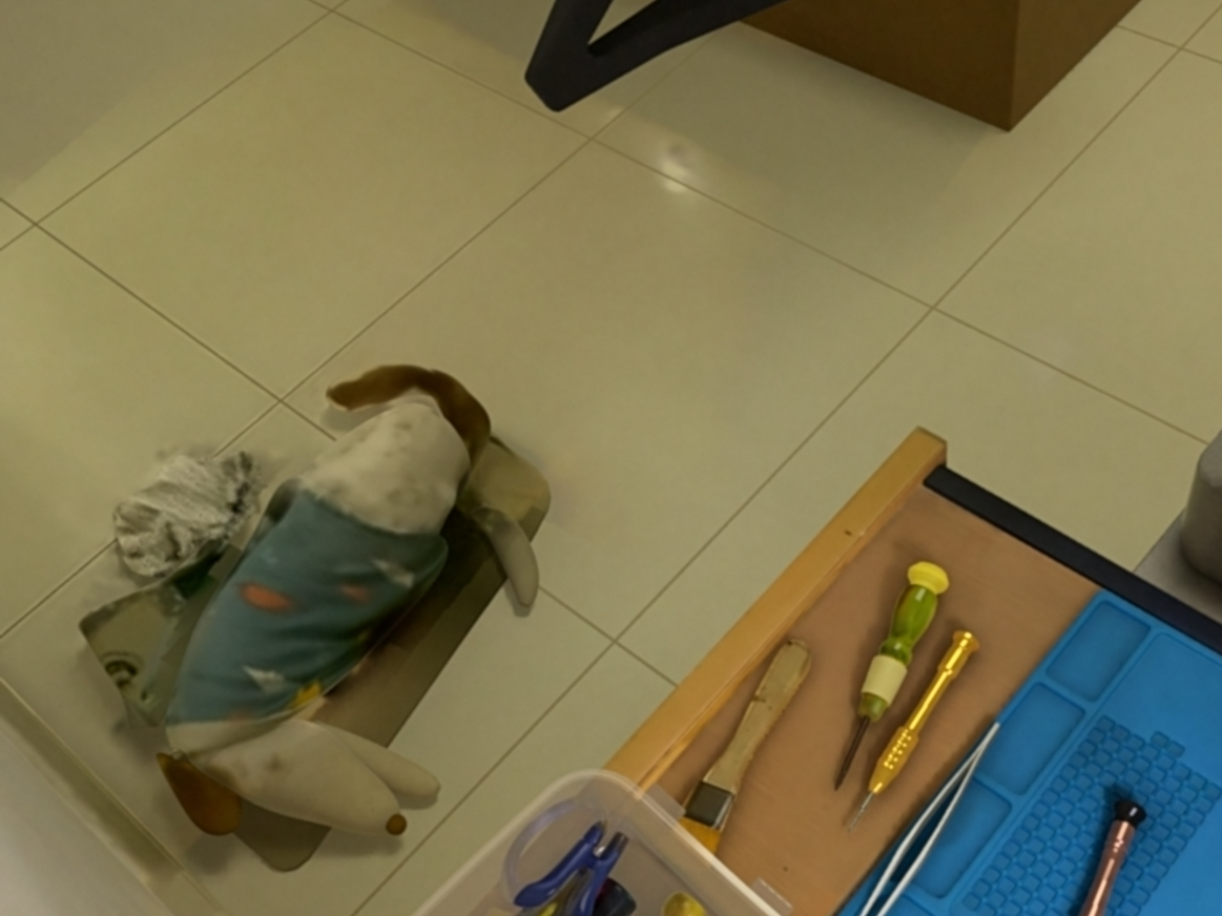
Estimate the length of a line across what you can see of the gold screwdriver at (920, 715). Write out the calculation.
Physical size ≈ 10.2 cm
Edges: (864, 810), (970, 634)
Size in the image = √((970 − 864)² + (810 − 634)²) = 205 px
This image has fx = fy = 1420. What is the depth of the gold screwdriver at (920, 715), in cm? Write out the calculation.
Distance from the camera = focal length × physical size / size in the image = 1420 × 10.2 / 205 = 70.7 cm
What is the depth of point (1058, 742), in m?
0.66
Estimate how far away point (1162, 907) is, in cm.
60.8
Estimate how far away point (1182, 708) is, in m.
0.66
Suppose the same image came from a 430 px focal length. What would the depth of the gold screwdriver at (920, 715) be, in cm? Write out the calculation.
Distance from the camera = focal length × physical size / size in the image = 430 × 10.2 / 205 = 21.4 cm
